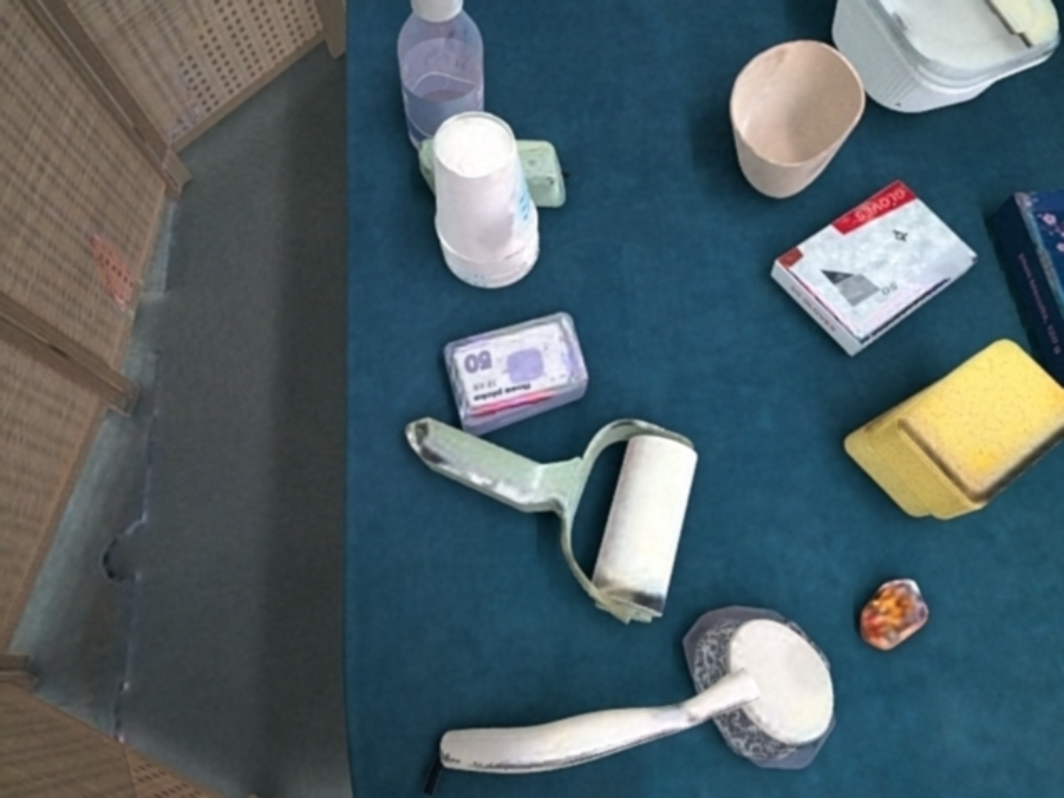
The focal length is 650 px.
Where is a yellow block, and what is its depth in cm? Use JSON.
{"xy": [1017, 426], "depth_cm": 38.6}
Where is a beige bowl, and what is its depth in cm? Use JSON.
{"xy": [779, 137], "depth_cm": 52.5}
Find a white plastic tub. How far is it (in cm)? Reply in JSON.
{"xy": [891, 92], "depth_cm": 53.2}
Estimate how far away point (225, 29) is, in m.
1.279
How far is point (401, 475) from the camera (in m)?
0.436
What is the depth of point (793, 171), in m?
0.454
